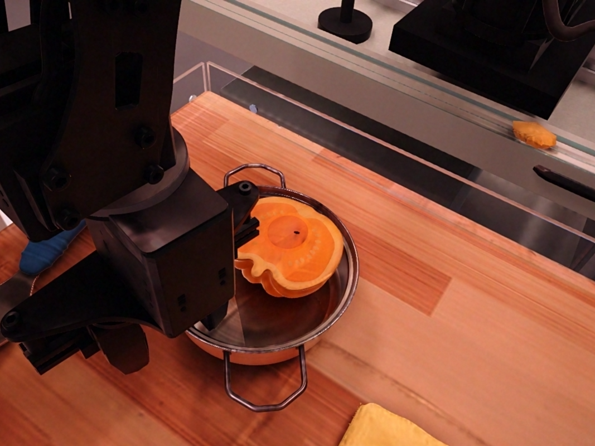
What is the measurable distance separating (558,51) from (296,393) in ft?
1.241

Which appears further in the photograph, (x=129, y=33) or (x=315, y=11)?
(x=315, y=11)

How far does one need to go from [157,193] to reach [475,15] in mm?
344

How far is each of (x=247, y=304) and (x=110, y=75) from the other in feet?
0.572

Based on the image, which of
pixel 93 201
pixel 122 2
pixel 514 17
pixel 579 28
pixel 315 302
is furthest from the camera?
pixel 514 17

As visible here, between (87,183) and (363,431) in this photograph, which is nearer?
(87,183)

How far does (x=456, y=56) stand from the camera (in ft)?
1.342

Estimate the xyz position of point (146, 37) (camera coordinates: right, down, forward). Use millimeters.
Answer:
(-31, -38, 105)

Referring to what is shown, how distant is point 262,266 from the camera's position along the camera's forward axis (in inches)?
9.56

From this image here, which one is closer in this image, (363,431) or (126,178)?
(126,178)

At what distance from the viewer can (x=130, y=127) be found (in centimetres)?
11.5

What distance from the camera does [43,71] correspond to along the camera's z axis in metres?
0.105

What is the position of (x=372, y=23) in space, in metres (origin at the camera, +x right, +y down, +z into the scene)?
(0.080, -0.213, 0.529)

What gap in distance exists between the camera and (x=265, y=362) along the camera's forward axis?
0.770ft

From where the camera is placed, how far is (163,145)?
5.43 inches

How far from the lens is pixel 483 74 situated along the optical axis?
0.404 meters

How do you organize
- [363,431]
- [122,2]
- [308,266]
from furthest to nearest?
[308,266] → [363,431] → [122,2]

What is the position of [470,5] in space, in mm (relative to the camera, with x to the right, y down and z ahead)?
(136, -171, 385)

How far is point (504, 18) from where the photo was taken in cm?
37.4

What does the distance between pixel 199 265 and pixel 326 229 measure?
4.57 inches

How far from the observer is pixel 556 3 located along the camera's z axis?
0.329 m

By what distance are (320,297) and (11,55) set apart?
18.9 centimetres

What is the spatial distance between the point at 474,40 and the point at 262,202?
0.850 ft
